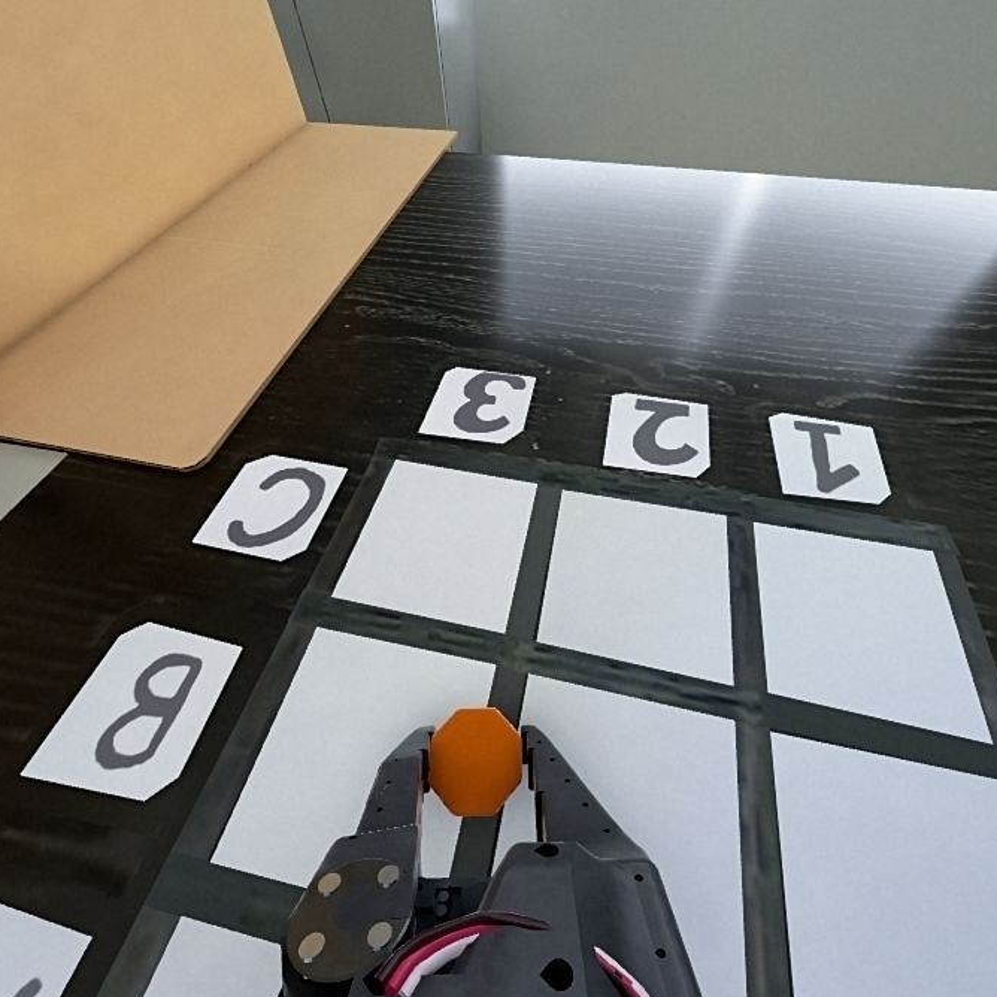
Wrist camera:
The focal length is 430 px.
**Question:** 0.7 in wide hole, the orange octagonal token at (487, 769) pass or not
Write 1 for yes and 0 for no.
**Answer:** 0

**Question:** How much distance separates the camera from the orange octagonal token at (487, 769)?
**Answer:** Roughly 135 mm.

